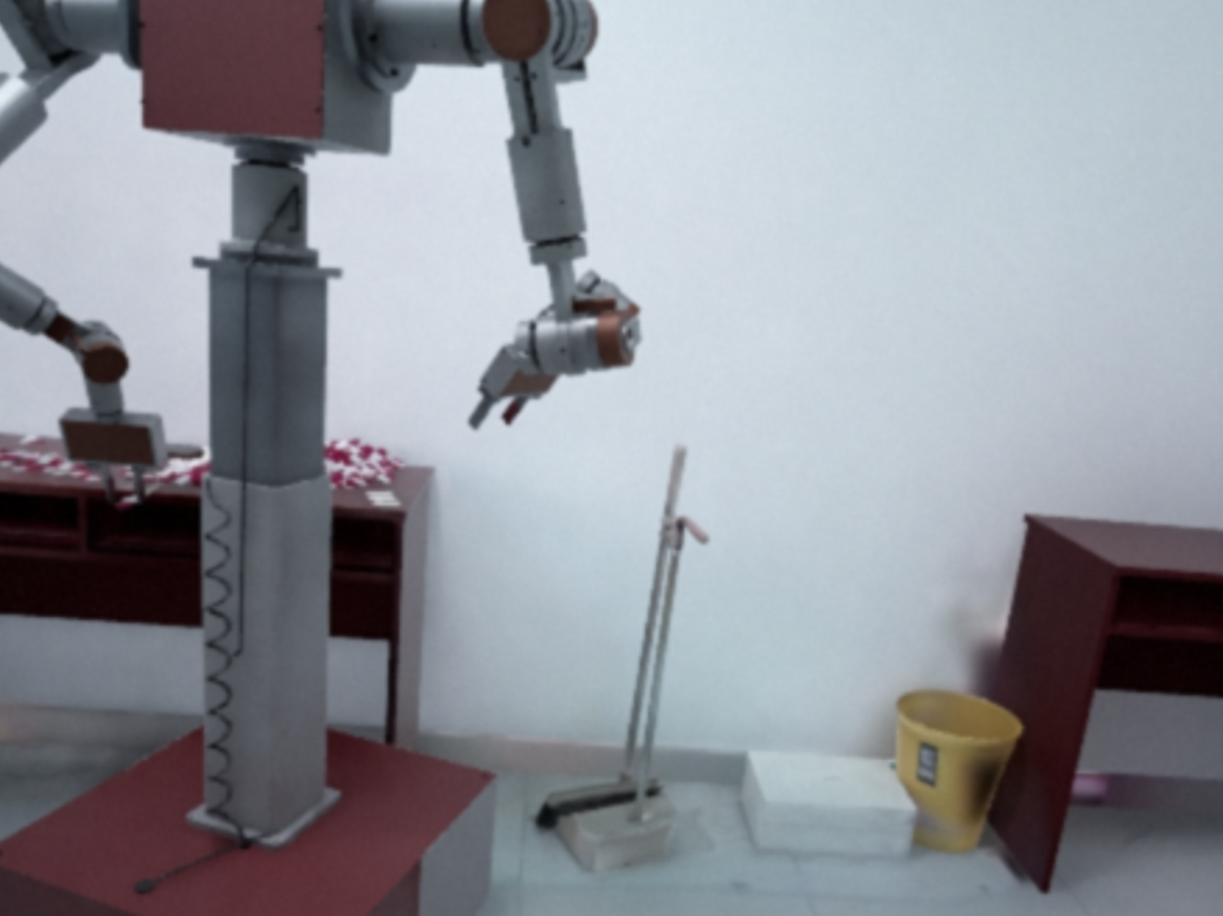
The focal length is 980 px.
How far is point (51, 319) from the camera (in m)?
1.461
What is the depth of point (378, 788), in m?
1.719
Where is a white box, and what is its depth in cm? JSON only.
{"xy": [841, 833], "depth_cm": 218.6}
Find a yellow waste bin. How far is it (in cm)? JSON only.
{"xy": [947, 755], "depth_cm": 218.4}
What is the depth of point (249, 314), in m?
1.364
